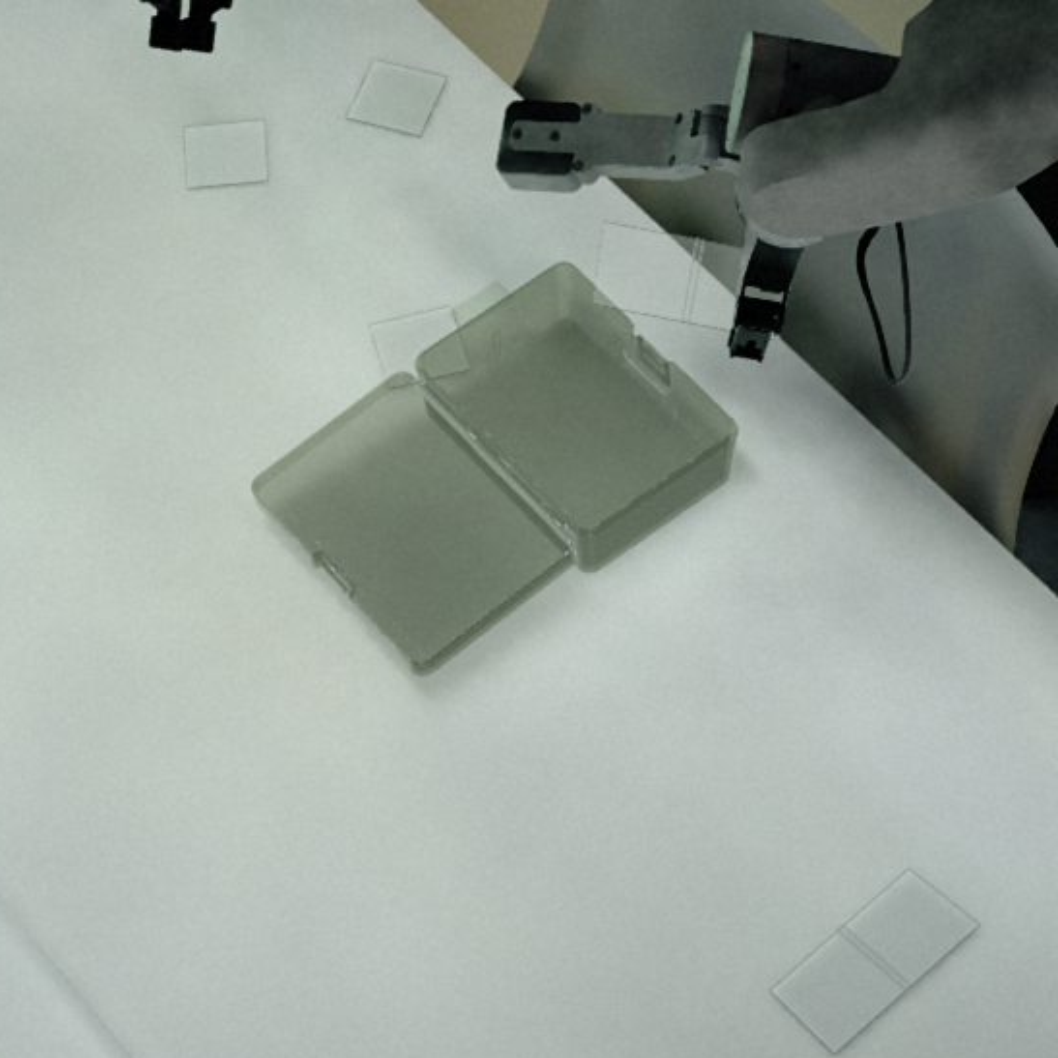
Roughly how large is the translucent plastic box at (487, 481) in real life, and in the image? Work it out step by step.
Actual span ≈ 22.7 cm
Edge pixels: (350, 600), (649, 343)
Span in pixels = √((649 − 350)² + (600 − 343)²) = 394 px
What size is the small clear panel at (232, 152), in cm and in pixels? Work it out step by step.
Actual span ≈ 4.9 cm
Edge pixels: (186, 157), (266, 150)
Span in pixels = √((266 − 186)² + (157 − 150)²) = 80 px
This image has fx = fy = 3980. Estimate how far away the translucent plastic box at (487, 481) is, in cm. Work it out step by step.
Distance = focal length × actual span ÷ span in pixels = 3980 × 22.7 ÷ 394 = 229.3 cm
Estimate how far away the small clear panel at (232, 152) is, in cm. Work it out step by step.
Distance = focal length × actual span ÷ span in pixels = 3980 × 4.9 ÷ 80 = 243.8 cm
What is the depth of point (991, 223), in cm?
217.7
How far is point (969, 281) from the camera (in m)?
2.204
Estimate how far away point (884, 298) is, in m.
2.273
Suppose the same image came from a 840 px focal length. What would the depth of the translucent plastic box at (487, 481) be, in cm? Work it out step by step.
Distance = focal length × actual span ÷ span in pixels = 840 × 22.7 ÷ 394 = 48.4 cm
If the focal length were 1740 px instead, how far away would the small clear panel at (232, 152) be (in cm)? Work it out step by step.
Distance = focal length × actual span ÷ span in pixels = 1740 × 4.9 ÷ 80 = 106.6 cm
